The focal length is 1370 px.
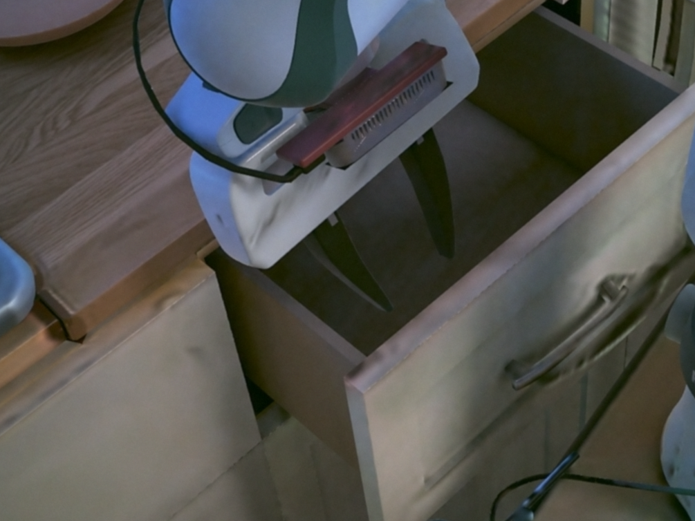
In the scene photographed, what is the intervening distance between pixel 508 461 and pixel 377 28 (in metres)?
0.918

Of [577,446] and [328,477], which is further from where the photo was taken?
[328,477]

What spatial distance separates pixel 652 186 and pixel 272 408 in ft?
1.142

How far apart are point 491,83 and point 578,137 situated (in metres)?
0.101

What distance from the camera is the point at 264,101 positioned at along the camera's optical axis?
635 millimetres

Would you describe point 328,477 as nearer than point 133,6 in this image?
No

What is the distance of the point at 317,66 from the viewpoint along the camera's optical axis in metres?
0.614

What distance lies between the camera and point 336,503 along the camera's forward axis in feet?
4.092

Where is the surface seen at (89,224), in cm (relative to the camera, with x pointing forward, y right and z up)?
(92.0, -17.3, 2.4)

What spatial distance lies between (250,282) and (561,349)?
0.228m

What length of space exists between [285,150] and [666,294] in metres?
0.489

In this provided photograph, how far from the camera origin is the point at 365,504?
1292 mm

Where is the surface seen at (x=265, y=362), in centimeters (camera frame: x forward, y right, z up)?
(104.5, -6.2, -7.8)

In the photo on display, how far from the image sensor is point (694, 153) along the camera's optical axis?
0.580m

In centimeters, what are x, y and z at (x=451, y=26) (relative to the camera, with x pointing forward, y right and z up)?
(83.6, 6.4, 14.3)

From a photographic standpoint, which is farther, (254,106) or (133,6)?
(133,6)

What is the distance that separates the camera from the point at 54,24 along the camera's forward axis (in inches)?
41.30

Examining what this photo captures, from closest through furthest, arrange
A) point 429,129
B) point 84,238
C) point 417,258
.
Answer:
1. point 429,129
2. point 84,238
3. point 417,258

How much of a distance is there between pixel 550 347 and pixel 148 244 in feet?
1.043

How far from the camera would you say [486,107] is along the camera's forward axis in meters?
1.246

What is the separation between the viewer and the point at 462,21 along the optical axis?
1012mm

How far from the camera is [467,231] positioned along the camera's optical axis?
3.817 feet

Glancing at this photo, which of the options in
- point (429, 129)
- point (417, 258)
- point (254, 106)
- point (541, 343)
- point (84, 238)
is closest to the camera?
point (254, 106)
